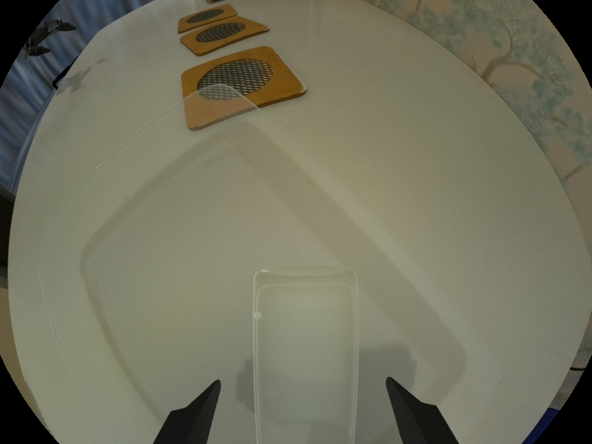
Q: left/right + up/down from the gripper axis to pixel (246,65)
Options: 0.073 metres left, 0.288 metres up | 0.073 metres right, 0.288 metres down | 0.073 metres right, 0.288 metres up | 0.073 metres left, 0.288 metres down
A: 0.073 metres left, 0.288 metres up
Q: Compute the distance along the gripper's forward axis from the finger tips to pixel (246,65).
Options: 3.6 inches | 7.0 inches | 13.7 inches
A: 7.0 inches
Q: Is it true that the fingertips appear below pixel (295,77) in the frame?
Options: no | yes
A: yes
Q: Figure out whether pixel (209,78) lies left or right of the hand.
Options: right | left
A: left
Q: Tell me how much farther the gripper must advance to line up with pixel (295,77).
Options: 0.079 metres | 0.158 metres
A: 0.158 metres
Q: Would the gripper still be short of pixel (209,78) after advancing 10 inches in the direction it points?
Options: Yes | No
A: No
